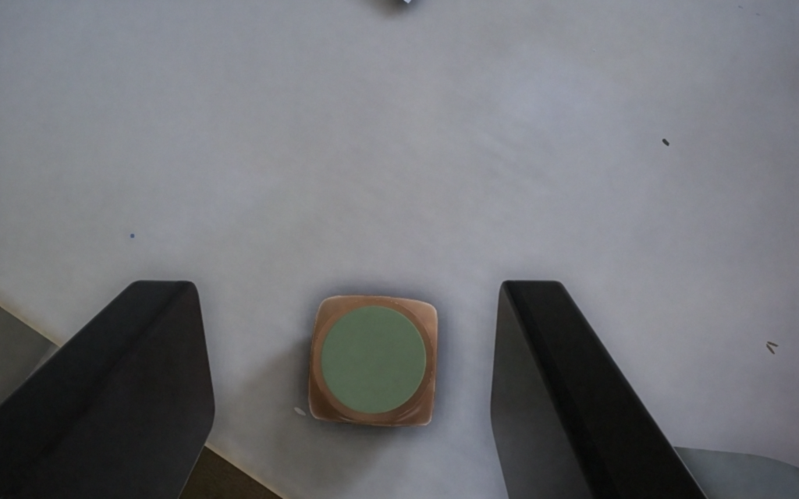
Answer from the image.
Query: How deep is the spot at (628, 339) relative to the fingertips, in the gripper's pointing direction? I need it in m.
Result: ~0.030 m.
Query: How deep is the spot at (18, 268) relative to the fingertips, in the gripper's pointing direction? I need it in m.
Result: ~0.037 m.
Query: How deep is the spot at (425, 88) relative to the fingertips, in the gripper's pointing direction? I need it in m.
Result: ~0.060 m.
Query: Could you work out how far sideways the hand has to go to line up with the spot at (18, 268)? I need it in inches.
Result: Left by 2.7 in.
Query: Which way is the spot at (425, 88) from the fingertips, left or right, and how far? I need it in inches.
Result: Right by 0.5 in.
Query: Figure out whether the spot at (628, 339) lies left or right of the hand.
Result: Right.
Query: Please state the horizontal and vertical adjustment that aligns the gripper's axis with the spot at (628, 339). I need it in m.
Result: Right by 0.050 m / down by 0.016 m.
